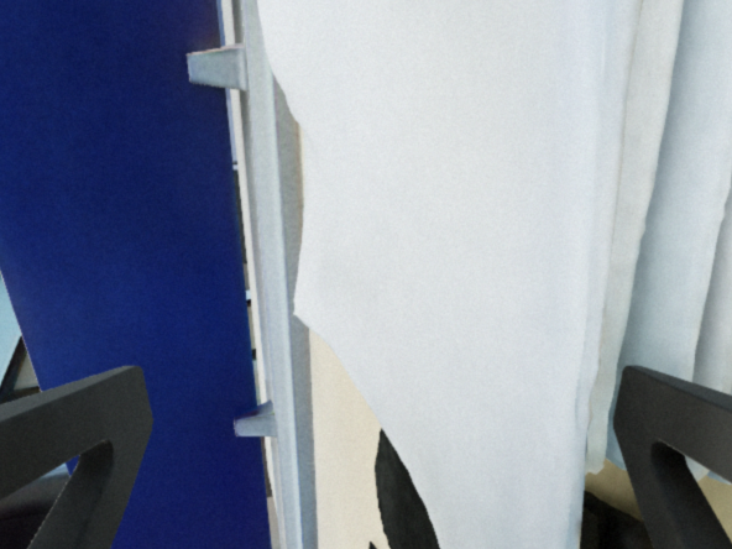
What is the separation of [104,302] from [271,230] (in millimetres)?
257

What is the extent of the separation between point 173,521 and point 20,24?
2.730 ft

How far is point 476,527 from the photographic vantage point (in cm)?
10.2

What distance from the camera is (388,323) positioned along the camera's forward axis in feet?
0.485

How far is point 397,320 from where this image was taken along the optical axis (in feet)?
0.463

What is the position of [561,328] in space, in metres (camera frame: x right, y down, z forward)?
(0.022, 0.006, 0.062)

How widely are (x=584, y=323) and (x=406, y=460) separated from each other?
0.105 m

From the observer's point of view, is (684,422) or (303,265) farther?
(303,265)

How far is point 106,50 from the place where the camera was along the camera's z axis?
25.83 inches

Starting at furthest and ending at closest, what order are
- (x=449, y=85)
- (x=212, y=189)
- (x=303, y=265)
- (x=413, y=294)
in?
1. (x=212, y=189)
2. (x=303, y=265)
3. (x=413, y=294)
4. (x=449, y=85)

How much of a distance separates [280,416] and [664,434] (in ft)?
2.983

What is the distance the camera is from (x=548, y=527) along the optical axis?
73mm

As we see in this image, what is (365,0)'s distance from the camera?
0.134 m

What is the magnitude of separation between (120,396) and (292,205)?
697 millimetres

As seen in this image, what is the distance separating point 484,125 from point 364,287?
0.305ft

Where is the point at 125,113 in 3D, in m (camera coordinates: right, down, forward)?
(-0.297, -0.199, 0.693)

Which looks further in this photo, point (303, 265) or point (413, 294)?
point (303, 265)

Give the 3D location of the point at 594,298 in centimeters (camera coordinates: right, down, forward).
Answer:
(2.5, 0.3, 6.0)

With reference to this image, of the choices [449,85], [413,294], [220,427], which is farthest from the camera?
[220,427]

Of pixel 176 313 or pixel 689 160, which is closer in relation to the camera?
pixel 689 160

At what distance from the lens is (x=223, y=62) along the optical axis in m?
0.687

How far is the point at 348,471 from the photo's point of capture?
72.9cm

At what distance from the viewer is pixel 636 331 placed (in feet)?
0.416
